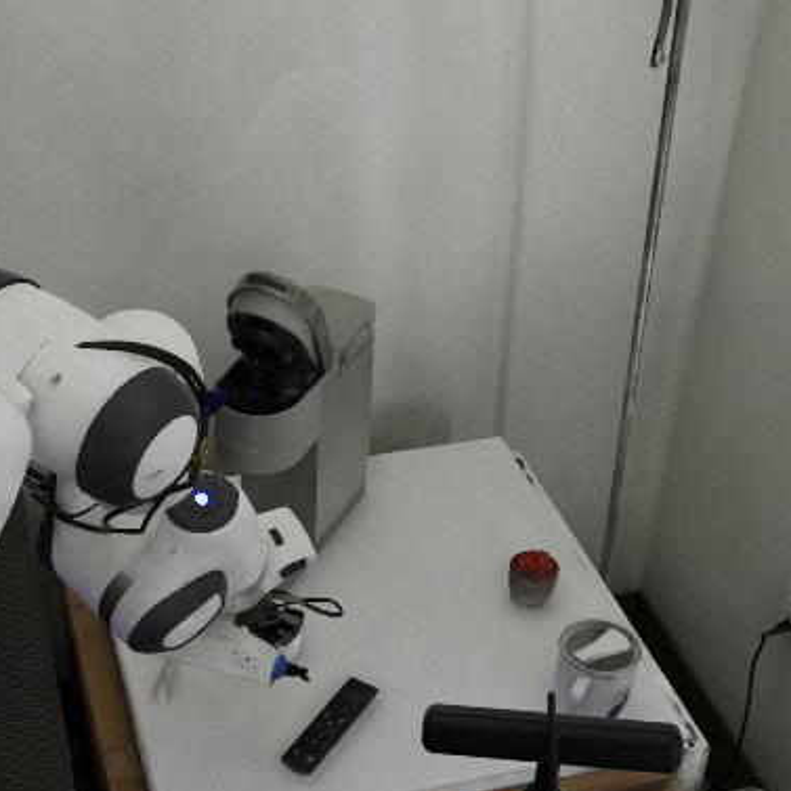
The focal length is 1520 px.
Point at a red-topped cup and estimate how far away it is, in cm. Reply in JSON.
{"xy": [529, 592], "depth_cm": 185.5}
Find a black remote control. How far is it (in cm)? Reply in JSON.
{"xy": [301, 754], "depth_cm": 166.9}
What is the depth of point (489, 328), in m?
2.301
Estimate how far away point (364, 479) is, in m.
2.028
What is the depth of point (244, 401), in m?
1.784
